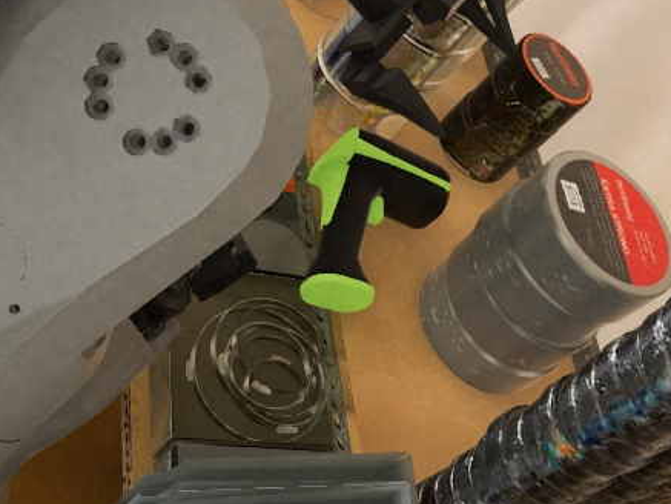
pixel <639, 297> distance to camera ... 78 cm
pixel <25, 495> compared to the grey duct tape roll near <630, 254>, nearer ... the grey duct tape roll near <630, 254>
estimated depth of the metal ring clamp near <287, 335> ... 142 cm
depth reading for pixel <490, 272> ... 83 cm
measured depth of pixel <648, 231> ... 83 cm
camera range to pixel <269, 360> ... 139 cm
depth separation pixel <575, 487> to pixel <510, 42> ... 12 cm
Euclidean the grey duct tape roll near <630, 254>–pixel <25, 495> ... 90 cm
